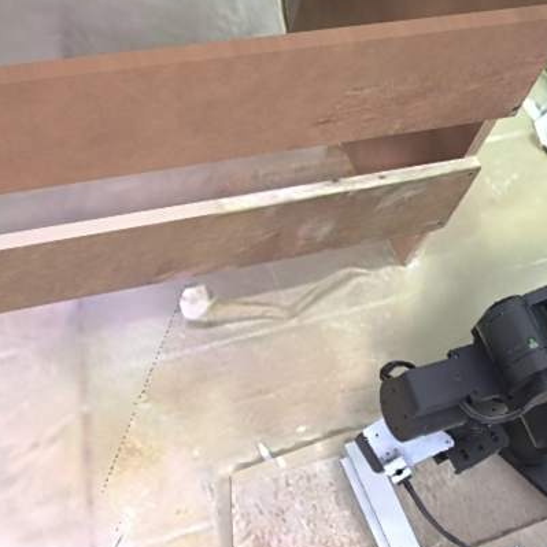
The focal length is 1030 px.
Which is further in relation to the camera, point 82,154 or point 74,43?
point 74,43

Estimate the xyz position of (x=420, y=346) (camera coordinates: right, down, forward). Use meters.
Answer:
(0.182, 0.090, 1.272)

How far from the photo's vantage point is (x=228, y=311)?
1245 mm

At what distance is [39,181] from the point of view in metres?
0.885

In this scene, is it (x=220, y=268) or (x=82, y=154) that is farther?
(x=220, y=268)

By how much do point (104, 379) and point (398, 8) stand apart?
1.759 ft

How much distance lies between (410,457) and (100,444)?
36.6cm

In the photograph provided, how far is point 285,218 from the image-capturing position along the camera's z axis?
1086 mm

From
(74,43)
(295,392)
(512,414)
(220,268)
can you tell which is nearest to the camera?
(512,414)

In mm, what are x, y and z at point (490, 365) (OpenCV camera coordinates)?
(185, 78, 868)

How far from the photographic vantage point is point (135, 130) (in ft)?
2.851

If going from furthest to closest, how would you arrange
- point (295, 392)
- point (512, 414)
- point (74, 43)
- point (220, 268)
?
point (74, 43)
point (295, 392)
point (220, 268)
point (512, 414)

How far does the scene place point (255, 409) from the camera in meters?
1.185

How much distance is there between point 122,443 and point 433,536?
35.7 cm

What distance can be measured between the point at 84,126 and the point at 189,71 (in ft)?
0.313

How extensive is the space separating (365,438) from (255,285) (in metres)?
0.361

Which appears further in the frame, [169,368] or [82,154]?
[169,368]

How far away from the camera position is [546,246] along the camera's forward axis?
1.392m

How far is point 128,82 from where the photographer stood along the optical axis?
2.674ft

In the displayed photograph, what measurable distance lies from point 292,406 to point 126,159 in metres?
0.415

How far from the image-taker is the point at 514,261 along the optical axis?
1368mm

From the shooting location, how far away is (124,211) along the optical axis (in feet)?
4.231

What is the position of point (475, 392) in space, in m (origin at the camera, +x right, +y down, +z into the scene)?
(0.169, 0.100, 0.851)
